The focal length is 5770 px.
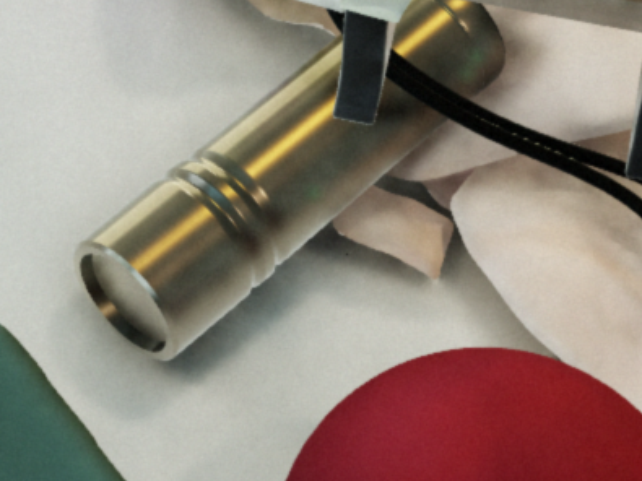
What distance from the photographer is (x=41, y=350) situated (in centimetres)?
104.5

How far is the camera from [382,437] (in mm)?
971

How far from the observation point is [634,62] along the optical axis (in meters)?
1.067

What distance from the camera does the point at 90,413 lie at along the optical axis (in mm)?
1040

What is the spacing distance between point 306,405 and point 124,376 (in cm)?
3.4

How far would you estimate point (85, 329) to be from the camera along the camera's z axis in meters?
1.049

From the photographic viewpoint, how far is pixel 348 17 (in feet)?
2.913

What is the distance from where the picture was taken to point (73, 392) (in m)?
1.041

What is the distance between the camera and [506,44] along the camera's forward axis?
1.076 m

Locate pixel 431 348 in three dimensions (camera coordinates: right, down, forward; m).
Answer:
(0.020, 0.020, 1.062)

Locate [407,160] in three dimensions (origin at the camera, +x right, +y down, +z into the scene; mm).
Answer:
(16, -15, 1065)

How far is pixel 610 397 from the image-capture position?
0.984 meters

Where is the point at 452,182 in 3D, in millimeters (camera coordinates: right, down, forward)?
(25, -11, 1075)
